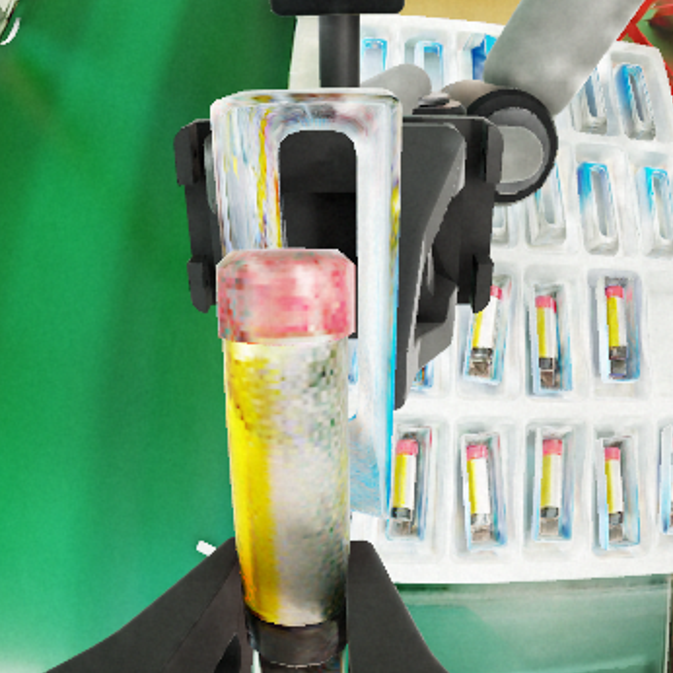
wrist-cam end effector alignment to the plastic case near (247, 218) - 0.4 inches left, 1.9 inches up
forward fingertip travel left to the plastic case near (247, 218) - 1.2 inches
